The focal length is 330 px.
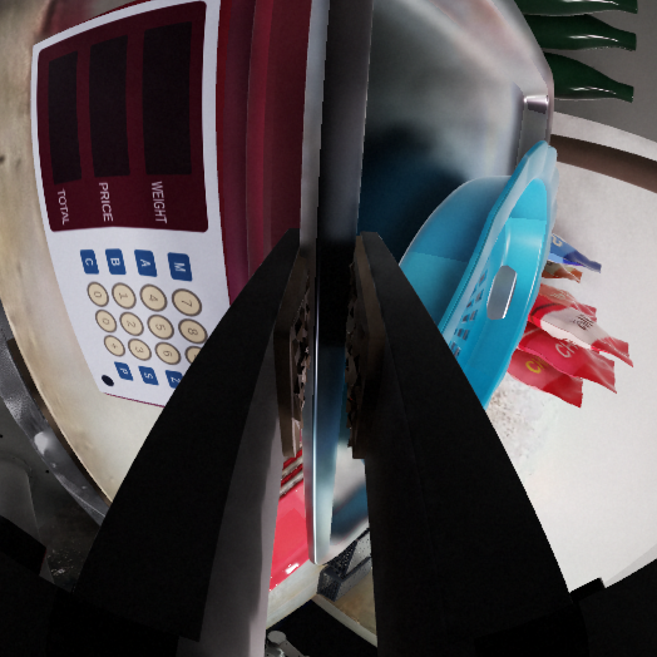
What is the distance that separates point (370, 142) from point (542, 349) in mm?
424

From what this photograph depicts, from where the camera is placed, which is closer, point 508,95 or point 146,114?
point 146,114

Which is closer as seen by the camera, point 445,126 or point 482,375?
point 445,126

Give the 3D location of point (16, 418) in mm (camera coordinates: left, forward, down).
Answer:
(467, 323, 136)

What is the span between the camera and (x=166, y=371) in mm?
182

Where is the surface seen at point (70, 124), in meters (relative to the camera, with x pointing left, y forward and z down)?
(0.129, 0.105, -0.099)

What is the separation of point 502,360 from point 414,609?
26.9cm

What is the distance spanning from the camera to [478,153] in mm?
142

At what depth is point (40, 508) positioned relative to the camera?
2.077 ft

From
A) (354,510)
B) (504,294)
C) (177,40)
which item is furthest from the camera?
(504,294)

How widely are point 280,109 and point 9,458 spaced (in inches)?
40.24

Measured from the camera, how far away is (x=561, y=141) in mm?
313

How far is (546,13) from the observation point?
21.0cm

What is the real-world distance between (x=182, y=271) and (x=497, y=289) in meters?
0.22

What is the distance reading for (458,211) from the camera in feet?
0.35

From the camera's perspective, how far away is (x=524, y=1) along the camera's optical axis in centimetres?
20.8

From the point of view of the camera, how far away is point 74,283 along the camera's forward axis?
0.505ft
